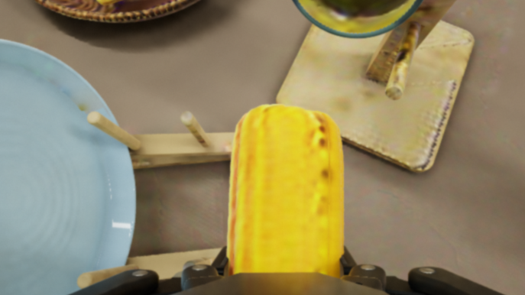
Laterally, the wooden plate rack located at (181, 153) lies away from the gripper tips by 8.8 centimetres left.
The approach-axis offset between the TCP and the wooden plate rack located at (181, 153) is 14.2 centimetres.
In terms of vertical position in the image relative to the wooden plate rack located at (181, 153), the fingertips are further down.
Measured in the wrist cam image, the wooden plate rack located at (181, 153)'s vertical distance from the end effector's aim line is 5.3 centimetres up.
